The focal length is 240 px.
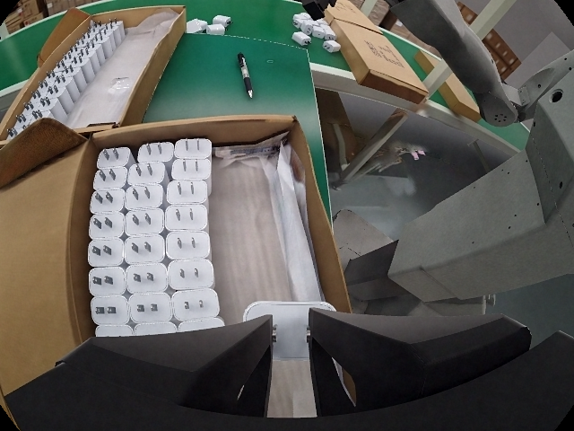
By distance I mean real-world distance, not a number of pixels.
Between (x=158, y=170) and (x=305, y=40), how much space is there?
25.16 inches

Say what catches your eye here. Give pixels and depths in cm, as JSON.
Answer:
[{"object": "white charger plug", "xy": [135, 175], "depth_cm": 21.0}]

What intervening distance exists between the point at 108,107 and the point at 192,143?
0.20 m

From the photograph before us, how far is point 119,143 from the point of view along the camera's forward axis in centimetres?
21.7

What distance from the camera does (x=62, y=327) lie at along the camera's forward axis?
12.8 cm

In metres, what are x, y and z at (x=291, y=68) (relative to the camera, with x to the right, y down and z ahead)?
(0.008, -0.297, 0.417)

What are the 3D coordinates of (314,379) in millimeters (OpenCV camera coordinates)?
(9, 54, 65)

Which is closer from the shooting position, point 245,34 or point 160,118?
point 160,118

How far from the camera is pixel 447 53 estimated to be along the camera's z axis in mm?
306

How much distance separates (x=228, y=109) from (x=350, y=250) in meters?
0.71

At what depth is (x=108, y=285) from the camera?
16.6 cm

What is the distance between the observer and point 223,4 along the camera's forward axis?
0.63 meters

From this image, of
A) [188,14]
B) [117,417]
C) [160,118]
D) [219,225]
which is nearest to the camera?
[117,417]

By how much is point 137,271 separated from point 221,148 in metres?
0.17

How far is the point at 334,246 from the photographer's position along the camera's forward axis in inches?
8.85

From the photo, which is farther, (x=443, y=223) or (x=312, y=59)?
(x=312, y=59)

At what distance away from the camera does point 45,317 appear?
0.417 ft

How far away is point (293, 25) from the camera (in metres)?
0.66
